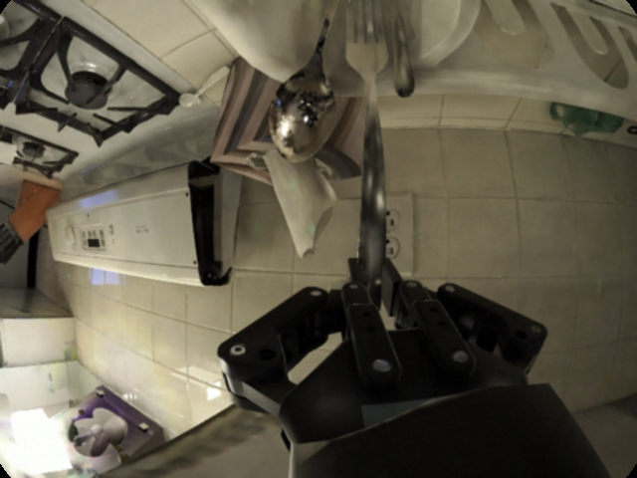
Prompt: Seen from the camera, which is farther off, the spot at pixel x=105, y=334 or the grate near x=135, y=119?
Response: The spot at pixel x=105, y=334

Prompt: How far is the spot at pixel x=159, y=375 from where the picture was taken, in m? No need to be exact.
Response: Approx. 0.46 meters

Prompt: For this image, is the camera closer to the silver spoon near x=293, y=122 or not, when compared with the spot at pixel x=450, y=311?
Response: No

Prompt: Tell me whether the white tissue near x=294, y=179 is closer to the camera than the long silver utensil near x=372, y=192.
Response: No

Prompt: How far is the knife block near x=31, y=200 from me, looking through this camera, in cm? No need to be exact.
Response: Approx. 53 centimeters

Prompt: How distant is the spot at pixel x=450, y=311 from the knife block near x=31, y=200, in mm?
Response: Approx. 1142 millimeters

